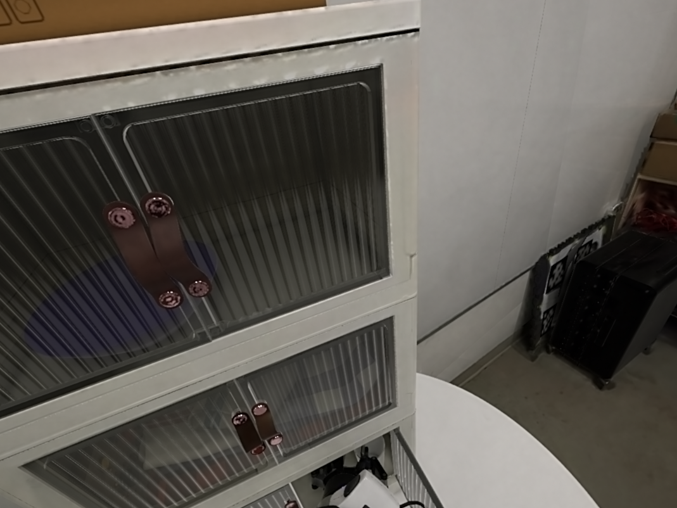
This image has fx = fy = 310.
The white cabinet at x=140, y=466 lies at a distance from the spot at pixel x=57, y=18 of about 0.418 m.
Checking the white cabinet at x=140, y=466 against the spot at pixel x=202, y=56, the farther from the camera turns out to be the white cabinet at x=140, y=466.
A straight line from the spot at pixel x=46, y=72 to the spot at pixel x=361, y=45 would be 0.189 m long.
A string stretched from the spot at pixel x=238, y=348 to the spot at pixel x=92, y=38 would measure 0.259 m.
